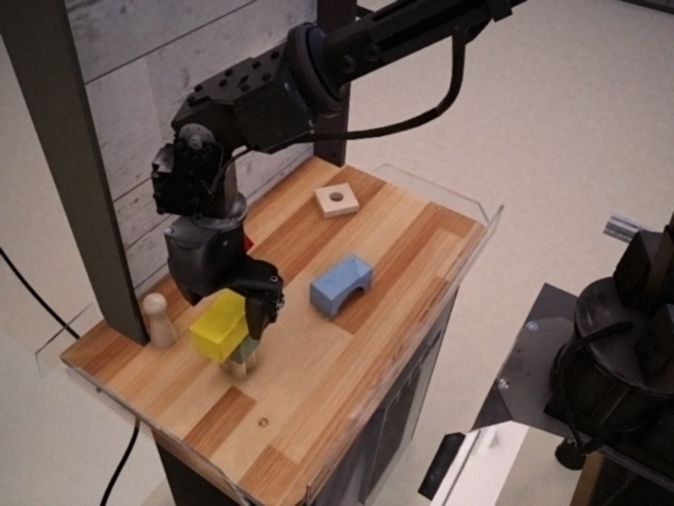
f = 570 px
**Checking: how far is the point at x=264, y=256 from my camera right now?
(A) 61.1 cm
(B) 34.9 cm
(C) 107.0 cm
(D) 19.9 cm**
(A)

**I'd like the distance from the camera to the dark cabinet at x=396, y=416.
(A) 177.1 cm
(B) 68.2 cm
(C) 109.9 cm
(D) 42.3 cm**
(B)

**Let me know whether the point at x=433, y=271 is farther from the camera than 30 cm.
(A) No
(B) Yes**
(B)

